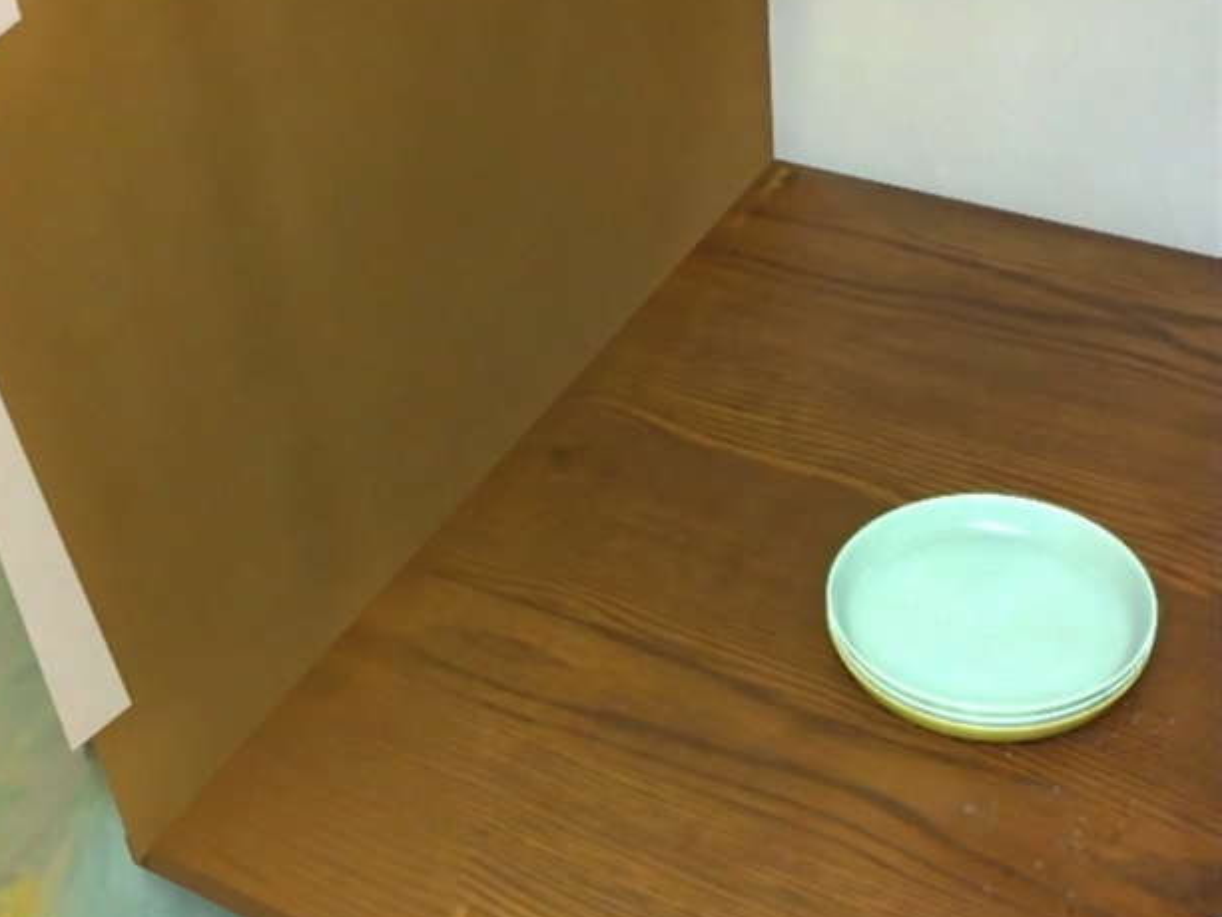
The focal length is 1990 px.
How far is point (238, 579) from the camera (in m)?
1.14
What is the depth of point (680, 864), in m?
1.08
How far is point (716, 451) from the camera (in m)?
1.34
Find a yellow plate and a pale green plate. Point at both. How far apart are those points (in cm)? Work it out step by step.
Yellow plate: at (991, 736), depth ≈ 110.4 cm
Pale green plate: at (1033, 622), depth ≈ 116.2 cm
Offset in the image plane ≈ 7.0 cm
Depth offset = 116.2 − 110.4 = 5.8 cm
Distance = √(offset in the image plane² + depth offset²) = √(7.0² + 5.8²) = 9.1 cm
